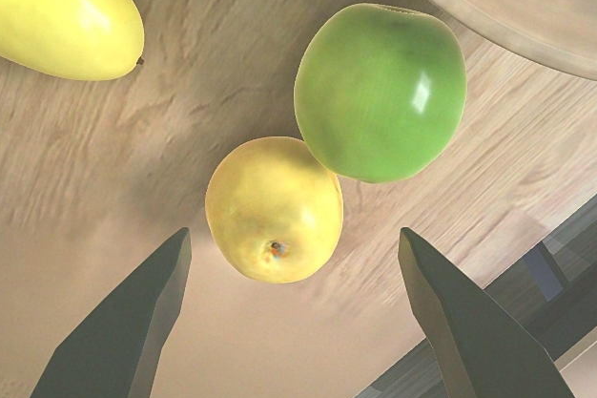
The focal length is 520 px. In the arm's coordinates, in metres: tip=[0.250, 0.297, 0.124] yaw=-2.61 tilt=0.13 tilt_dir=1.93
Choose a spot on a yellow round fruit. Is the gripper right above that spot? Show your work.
Yellow round fruit: pixel (289, 215)
Going straight down, the gripper lands at: (295, 181)
Offset right in the picture ~ -0.003 m
Offset up in the picture ~ -0.011 m
Picture right, in the arm's axes = (cos(yaw), sin(yaw)) = (cos(-2.61), sin(-2.61)) = (-0.862, -0.507)
Picture up, in the arm's axes = (-sin(yaw), cos(yaw)) = (0.507, -0.862)
Move = offset right * picture right + offset up * picture up = -0.003 * (-0.862, -0.507) + (-0.011) * (0.507, -0.862) = (-0.003, 0.011) m
Target = tip + move = (0.250, 0.297) + (-0.003, 0.011) = (0.247, 0.308) m
Length of the move = sqrt((-0.003)**2 + 0.011**2) = 0.011 m
Lined up (within 0.02 m)? 0.011 < 0.02, so yes
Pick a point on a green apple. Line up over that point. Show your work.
Green apple: pixel (401, 91)
Going straight down, the gripper lands at: (295, 181)
Offset right in the picture ~ 0.043 m
Offset up in the picture ~ 0.053 m
Picture right, in the arm's axes = (cos(yaw), sin(yaw)) = (cos(-2.61), sin(-2.61)) = (-0.862, -0.507)
Picture up, in the arm's axes = (-sin(yaw), cos(yaw)) = (0.507, -0.862)
Move = offset right * picture right + offset up * picture up = 0.043 * (-0.862, -0.507) + 0.053 * (0.507, -0.862) = (-0.010, -0.067) m
Target = tip + move = (0.250, 0.297) + (-0.010, -0.067) = (0.240, 0.230) m
Length of the move = sqrt((-0.010)**2 + (-0.067)**2) = 0.068 m
Already lined up (within 0.02 m)? 0.068 >= 0.02, so no
